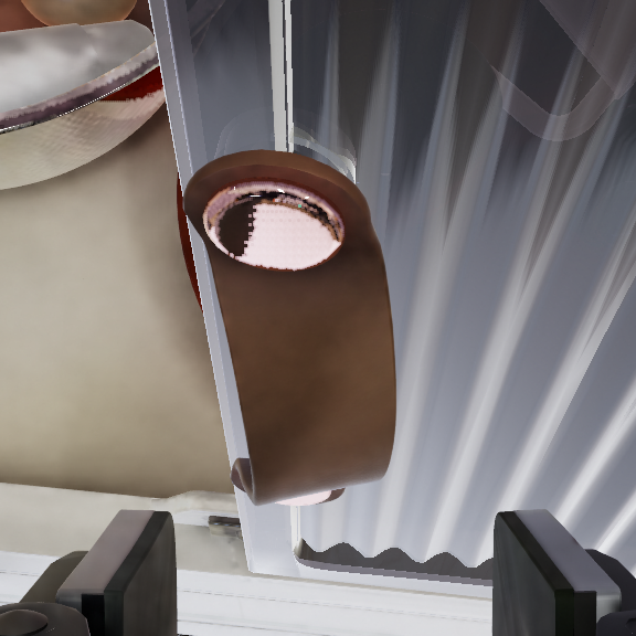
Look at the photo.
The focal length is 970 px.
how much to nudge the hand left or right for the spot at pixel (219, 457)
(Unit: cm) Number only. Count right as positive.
-3.4
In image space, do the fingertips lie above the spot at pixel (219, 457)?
No.
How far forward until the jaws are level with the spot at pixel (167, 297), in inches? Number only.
7.1
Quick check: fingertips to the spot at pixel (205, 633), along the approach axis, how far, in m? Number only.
0.138
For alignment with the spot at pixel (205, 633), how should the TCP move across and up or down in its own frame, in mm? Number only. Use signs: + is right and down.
(-37, 64)
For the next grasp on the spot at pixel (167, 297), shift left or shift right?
left
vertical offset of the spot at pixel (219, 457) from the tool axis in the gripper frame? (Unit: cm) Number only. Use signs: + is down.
1.6
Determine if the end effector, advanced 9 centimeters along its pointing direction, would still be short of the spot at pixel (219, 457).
Yes.
